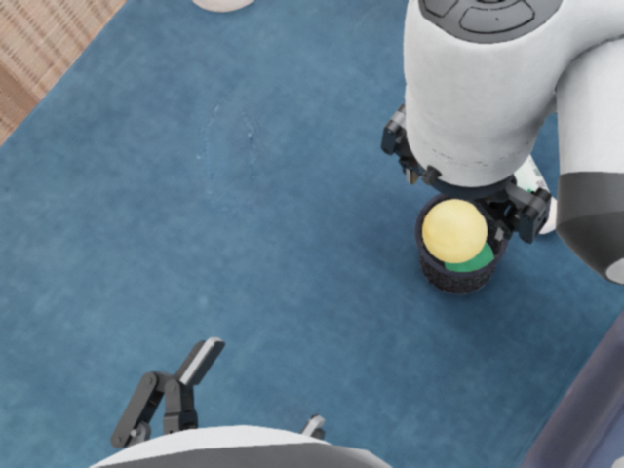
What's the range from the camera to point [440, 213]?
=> 730 mm.
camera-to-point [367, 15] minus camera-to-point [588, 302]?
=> I'd say 138 mm.
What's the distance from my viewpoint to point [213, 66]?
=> The camera is 935 mm from point [213, 66].
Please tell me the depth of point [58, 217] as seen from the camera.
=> About 903 mm.
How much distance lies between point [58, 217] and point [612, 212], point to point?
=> Around 708 mm, point to point.
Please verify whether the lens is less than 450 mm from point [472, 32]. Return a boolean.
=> true
